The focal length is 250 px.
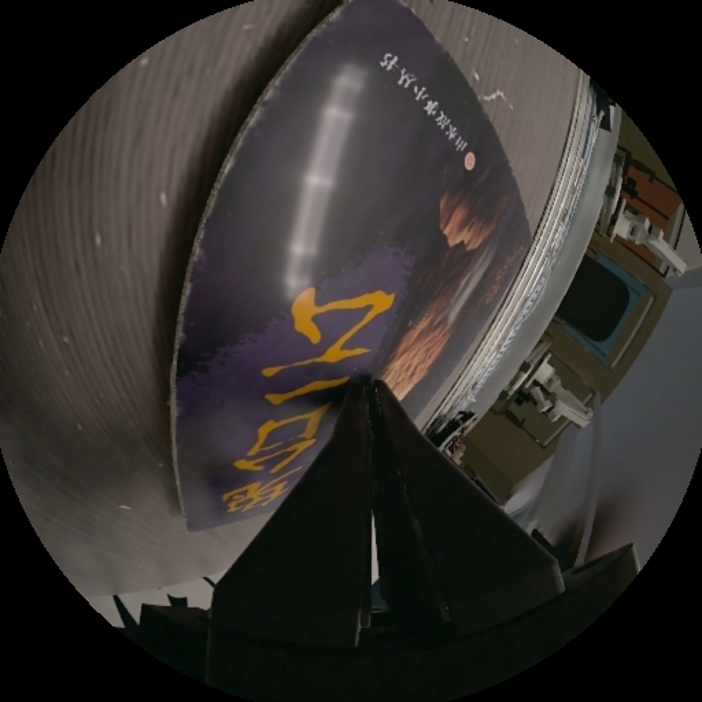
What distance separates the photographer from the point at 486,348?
0.215 meters

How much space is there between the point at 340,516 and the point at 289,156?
0.188ft

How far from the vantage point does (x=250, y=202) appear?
0.107 feet

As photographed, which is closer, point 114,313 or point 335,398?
point 114,313

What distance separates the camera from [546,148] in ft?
0.269

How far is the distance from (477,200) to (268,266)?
0.220 ft

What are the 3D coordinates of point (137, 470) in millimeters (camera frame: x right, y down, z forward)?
(-82, 46, 63)

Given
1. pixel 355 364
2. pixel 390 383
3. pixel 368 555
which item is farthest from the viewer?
pixel 390 383

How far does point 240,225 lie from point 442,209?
0.051 meters

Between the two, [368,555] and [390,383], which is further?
[390,383]

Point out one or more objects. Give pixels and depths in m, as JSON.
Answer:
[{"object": "dark book", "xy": [414, 178], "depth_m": 0.046}]

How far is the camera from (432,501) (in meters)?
0.034

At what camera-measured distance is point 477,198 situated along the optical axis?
0.202ft

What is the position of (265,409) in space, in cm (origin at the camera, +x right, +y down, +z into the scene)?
(-2.4, 1.6, 6.6)

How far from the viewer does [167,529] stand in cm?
10.1

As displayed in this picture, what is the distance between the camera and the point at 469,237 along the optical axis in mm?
72

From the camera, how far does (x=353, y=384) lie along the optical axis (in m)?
0.085

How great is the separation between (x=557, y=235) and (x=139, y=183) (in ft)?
0.976
